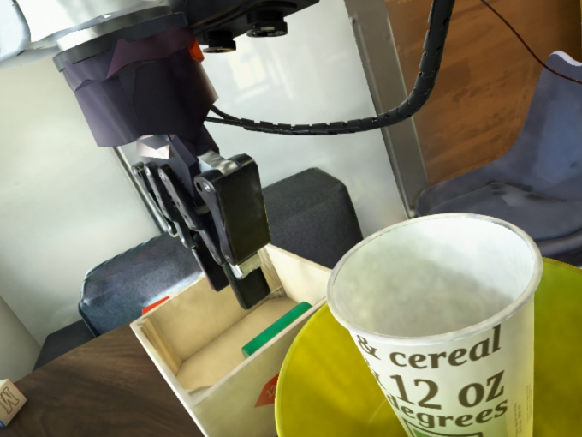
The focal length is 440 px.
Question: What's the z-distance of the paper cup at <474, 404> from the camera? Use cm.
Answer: Around 17.2cm

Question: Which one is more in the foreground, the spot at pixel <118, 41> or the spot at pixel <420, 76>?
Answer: The spot at pixel <118, 41>

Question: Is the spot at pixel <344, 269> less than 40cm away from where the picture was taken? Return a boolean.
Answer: True

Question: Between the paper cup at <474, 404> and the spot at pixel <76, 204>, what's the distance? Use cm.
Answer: Around 161.8cm

